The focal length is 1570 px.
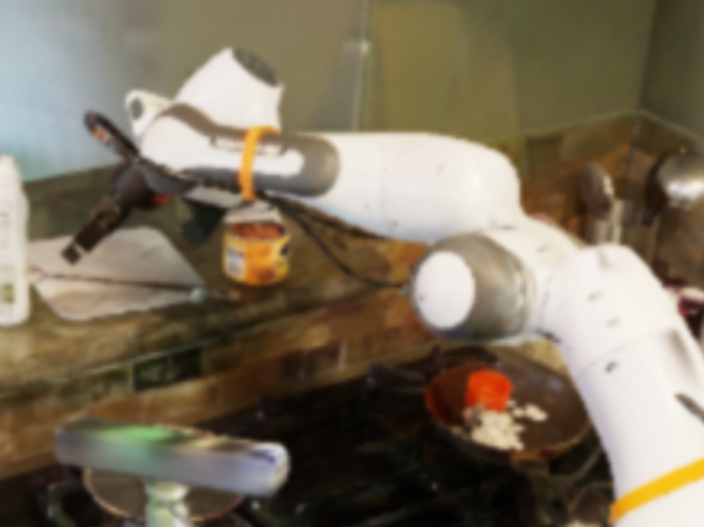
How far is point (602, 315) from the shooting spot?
1.380 m

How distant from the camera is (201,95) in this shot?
175.1cm

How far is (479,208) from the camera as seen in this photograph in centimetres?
149.2

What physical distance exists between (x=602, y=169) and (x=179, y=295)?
2.175ft

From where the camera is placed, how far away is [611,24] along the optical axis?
7.326 ft

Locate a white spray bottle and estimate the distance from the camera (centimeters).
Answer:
(11, 308), 183.1 centimeters

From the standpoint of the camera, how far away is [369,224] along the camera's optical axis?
1573 mm

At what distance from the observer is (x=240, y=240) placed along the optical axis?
196.2cm

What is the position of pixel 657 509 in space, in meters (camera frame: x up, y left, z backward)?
(-0.202, -0.250, -1.303)

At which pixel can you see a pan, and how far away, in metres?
[569,408], 1.955 metres

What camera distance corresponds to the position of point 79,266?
197.7 centimetres

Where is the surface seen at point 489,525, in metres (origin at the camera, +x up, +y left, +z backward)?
(-0.295, -0.154, -1.780)

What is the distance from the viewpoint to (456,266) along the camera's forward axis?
1.417 m
